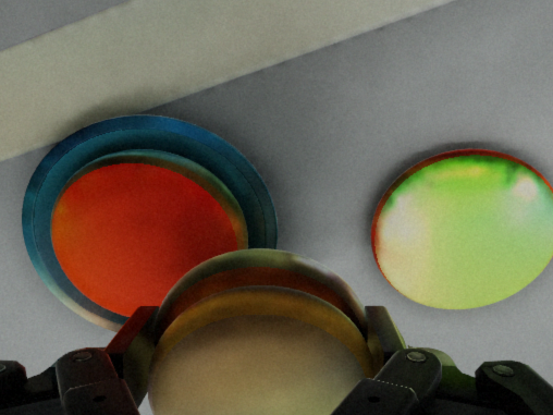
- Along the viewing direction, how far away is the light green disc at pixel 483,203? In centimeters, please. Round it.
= 20
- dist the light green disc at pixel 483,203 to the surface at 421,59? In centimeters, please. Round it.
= 6
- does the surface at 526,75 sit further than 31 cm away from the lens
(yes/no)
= No.
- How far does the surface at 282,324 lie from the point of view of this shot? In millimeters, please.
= 136
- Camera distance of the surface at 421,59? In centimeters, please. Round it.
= 19
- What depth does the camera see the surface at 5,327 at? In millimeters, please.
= 246
